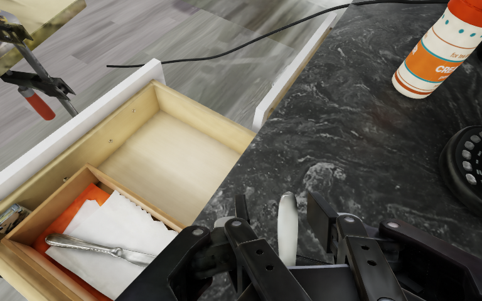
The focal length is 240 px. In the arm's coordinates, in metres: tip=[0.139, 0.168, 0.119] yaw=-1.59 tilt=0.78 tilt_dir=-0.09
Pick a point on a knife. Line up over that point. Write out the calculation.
Knife: pixel (58, 239)
Where the gripper would land: (251, 245)
Gap right in the picture ≈ -0.287 m
Gap up in the picture ≈ 0.038 m
Picture right, in the arm's axes = (cos(yaw), sin(yaw)) = (cos(-1.59), sin(-1.59)) = (-0.019, -1.000)
Picture up, in the arm's axes = (-sin(yaw), cos(yaw)) = (1.000, -0.019)
Move = gap right × picture right + gap up × picture up = -0.287 × (-0.019, -1.000) + 0.038 × (1.000, -0.019) = (0.043, 0.286) m
Goal = tip + move = (0.139, 0.168) + (0.043, 0.286) = (0.182, 0.454) m
Length of the move = √(0.043² + 0.286²) = 0.289 m
Lined up before the move (within 0.02 m)? 0.289 ≥ 0.02, so no
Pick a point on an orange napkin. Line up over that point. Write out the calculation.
Orange napkin: pixel (76, 205)
Where the gripper would land: (251, 245)
Gap right in the picture ≈ -0.282 m
Gap up in the picture ≈ 0.096 m
Picture right, in the arm's axes = (cos(yaw), sin(yaw)) = (cos(-1.59), sin(-1.59)) = (-0.019, -1.000)
Picture up, in the arm's axes = (-sin(yaw), cos(yaw)) = (1.000, -0.019)
Move = gap right × picture right + gap up × picture up = -0.282 × (-0.019, -1.000) + 0.096 × (1.000, -0.019) = (0.101, 0.280) m
Goal = tip + move = (0.139, 0.168) + (0.101, 0.280) = (0.240, 0.448) m
Length of the move = √(0.101² + 0.280²) = 0.298 m
Lined up before the move (within 0.02 m)? 0.298 ≥ 0.02, so no
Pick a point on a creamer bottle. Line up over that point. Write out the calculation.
Creamer bottle: pixel (442, 44)
Where the gripper would land: (251, 245)
Gap right in the picture ≈ 0.287 m
Gap up in the picture ≈ 0.260 m
Picture right, in the arm's axes = (cos(yaw), sin(yaw)) = (cos(-1.59), sin(-1.59)) = (-0.019, -1.000)
Picture up, in the arm's axes = (-sin(yaw), cos(yaw)) = (1.000, -0.019)
Move = gap right × picture right + gap up × picture up = 0.287 × (-0.019, -1.000) + 0.260 × (1.000, -0.019) = (0.255, -0.292) m
Goal = tip + move = (0.139, 0.168) + (0.255, -0.292) = (0.394, -0.124) m
Length of the move = √(0.255² + (-0.292)²) = 0.388 m
Lined up before the move (within 0.02 m)? 0.388 ≥ 0.02, so no
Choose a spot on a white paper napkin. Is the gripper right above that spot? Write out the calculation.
White paper napkin: pixel (117, 222)
Where the gripper would land: (251, 245)
Gap right in the picture ≈ -0.209 m
Gap up in the picture ≈ 0.068 m
Picture right, in the arm's axes = (cos(yaw), sin(yaw)) = (cos(-1.59), sin(-1.59)) = (-0.019, -1.000)
Picture up, in the arm's axes = (-sin(yaw), cos(yaw)) = (1.000, -0.019)
Move = gap right × picture right + gap up × picture up = -0.209 × (-0.019, -1.000) + 0.068 × (1.000, -0.019) = (0.072, 0.208) m
Goal = tip + move = (0.139, 0.168) + (0.072, 0.208) = (0.211, 0.376) m
Length of the move = √(0.072² + 0.208²) = 0.220 m
Lined up (within 0.02 m)? 0.220 ≥ 0.02, so no
